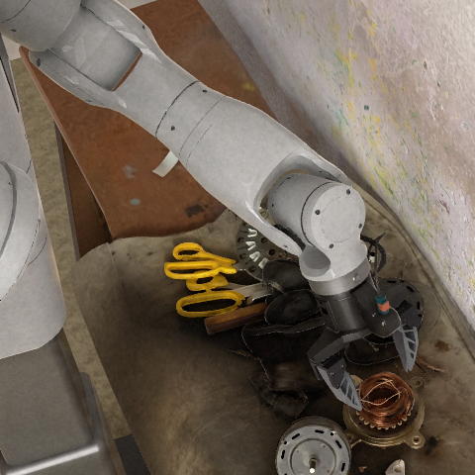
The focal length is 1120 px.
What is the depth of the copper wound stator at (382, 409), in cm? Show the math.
Physical size ≈ 10.4 cm
Edge pixels: (343, 409), (424, 411)
Size in the image = sqrt((424 - 343)^2 + (411 - 409)^2) = 81 px
Distance from the camera = focal length * physical size / size in the image = 1120 * 10.4 / 81 = 143.8 cm
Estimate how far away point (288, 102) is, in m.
2.020
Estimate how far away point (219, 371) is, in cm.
152.4
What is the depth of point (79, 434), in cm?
125.1
